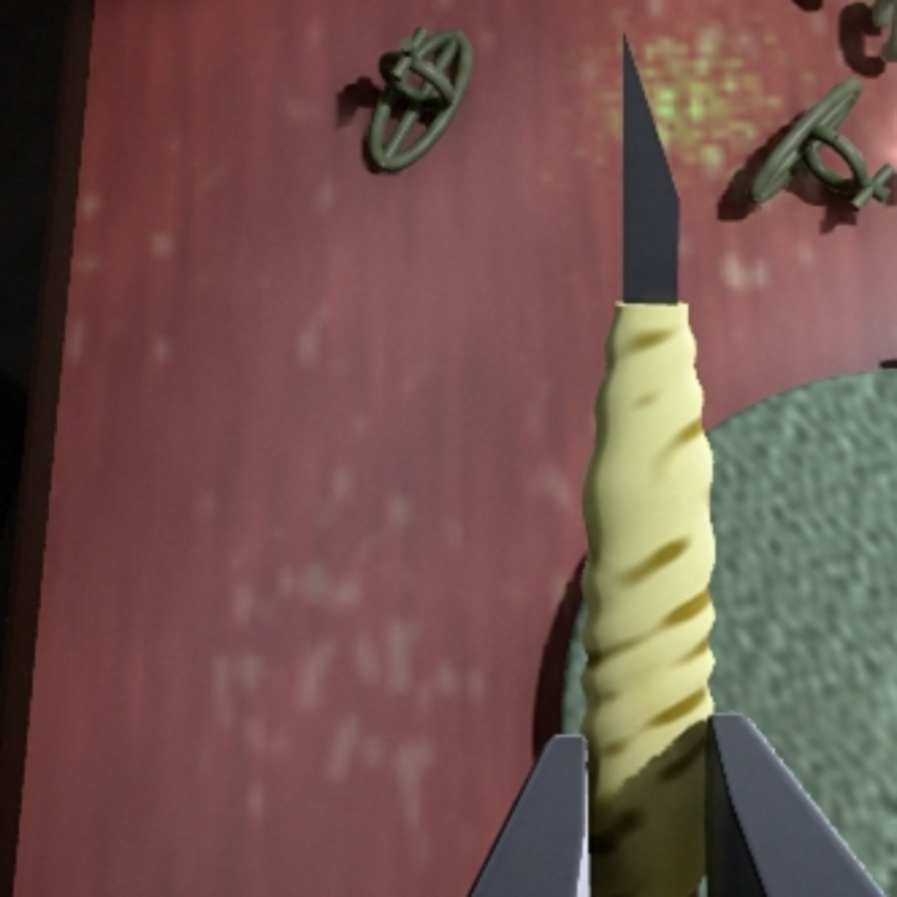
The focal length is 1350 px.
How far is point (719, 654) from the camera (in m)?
0.207
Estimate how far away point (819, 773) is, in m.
0.202
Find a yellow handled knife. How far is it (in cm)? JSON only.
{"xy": [659, 852], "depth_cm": 11.2}
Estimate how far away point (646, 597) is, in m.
0.107
